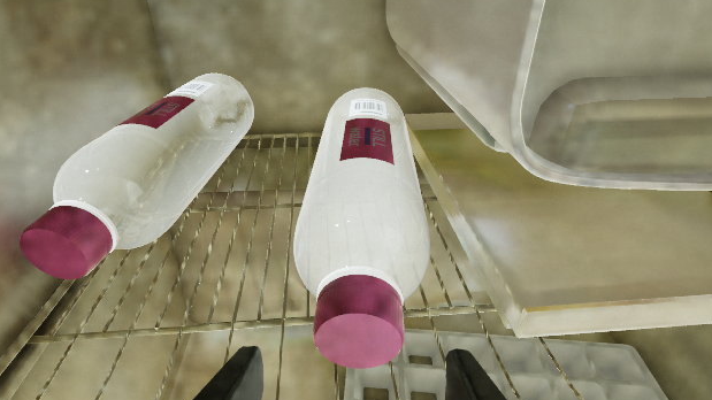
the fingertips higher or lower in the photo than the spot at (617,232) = Lower.
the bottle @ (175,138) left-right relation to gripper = Left.
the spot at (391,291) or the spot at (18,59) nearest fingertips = The spot at (391,291).
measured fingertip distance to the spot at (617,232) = 0.190 m.
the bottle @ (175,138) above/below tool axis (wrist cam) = 0.013 m up.
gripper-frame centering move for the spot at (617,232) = 0.147 m right / 0.034 m down.
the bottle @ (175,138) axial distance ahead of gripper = 0.131 m.
